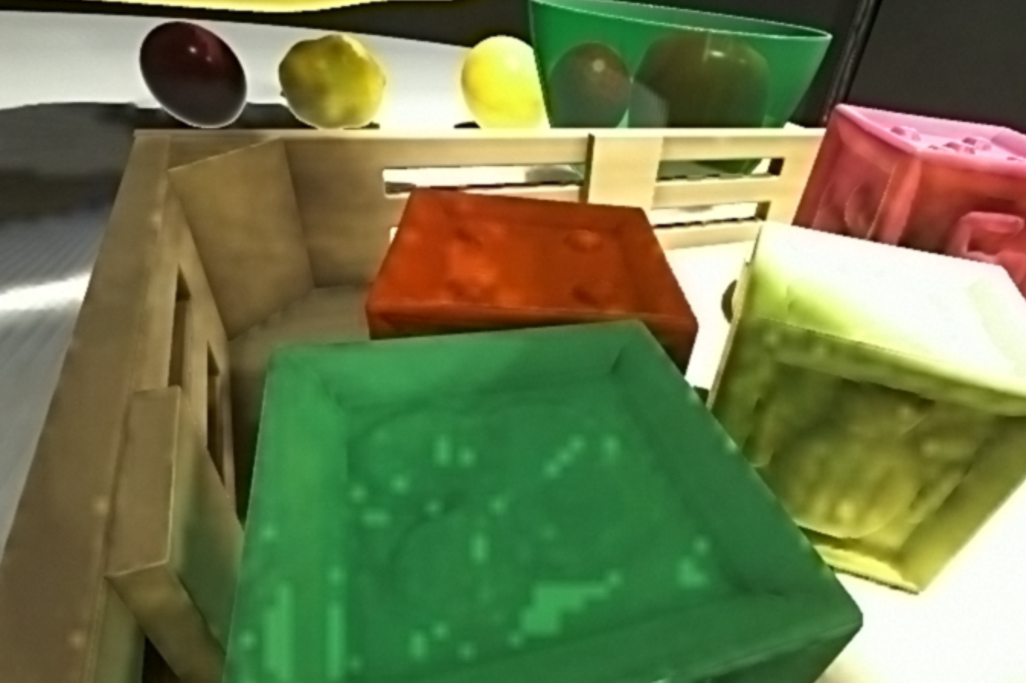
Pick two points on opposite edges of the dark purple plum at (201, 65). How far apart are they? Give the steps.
Physical size ≈ 5.0 cm
Edges: (161, 106), (225, 42)
Apparent size = √((225 − 161)² + (106 − 42)²) = 91 px
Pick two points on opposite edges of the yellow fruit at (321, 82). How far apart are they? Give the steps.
Physical size ≈ 6.0 cm
Edges: (280, 86), (385, 77)
Apparent size = √((385 − 280)² + (86 − 77)²) = 105 px
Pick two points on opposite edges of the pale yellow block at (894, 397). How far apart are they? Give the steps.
Physical size ≈ 6.2 cm
Edges: (748, 263), (1007, 500)
Apparent size = √((1007 − 748)² + (500 − 263)²) = 351 px
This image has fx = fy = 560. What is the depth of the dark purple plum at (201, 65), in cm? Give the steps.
Distance from the camera = focal length × physical size ÷ apparent size = 560 × 5.0 ÷ 91 = 30.8 cm
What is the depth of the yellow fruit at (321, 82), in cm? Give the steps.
Distance from the camera = focal length × physical size ÷ apparent size = 560 × 6.0 ÷ 105 = 32.0 cm
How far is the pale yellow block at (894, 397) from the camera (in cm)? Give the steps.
Distance from the camera = focal length × physical size ÷ apparent size = 560 × 6.2 ÷ 351 = 9.9 cm
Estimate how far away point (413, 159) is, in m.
0.179
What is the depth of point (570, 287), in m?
0.103
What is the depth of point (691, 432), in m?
0.070
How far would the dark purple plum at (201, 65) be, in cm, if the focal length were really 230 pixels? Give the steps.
Distance from the camera = focal length × physical size ÷ apparent size = 230 × 5.0 ÷ 91 = 12.6 cm
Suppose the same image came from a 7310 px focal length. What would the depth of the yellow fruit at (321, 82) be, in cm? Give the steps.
Distance from the camera = focal length × physical size ÷ apparent size = 7310 × 6.0 ÷ 105 = 417.7 cm
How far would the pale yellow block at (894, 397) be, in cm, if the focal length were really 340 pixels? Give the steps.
Distance from the camera = focal length × physical size ÷ apparent size = 340 × 6.2 ÷ 351 = 6.0 cm
